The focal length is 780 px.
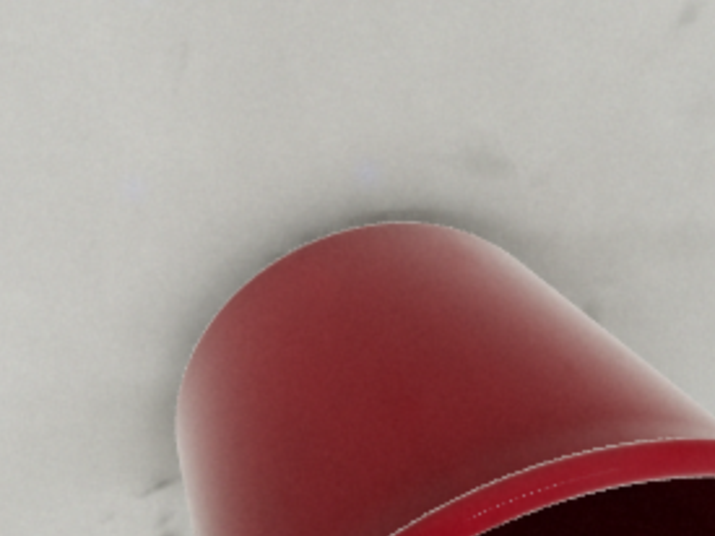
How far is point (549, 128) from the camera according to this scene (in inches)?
7.11

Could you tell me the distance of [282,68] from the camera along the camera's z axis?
0.511ft

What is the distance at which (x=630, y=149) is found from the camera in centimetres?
18.9

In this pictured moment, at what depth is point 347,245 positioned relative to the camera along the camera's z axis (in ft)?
0.507

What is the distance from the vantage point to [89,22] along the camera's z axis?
140mm

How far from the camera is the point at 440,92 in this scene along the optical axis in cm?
16.9

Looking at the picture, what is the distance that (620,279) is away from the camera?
20.4cm

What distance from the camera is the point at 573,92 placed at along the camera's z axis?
17.9cm

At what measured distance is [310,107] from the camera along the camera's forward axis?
0.528ft
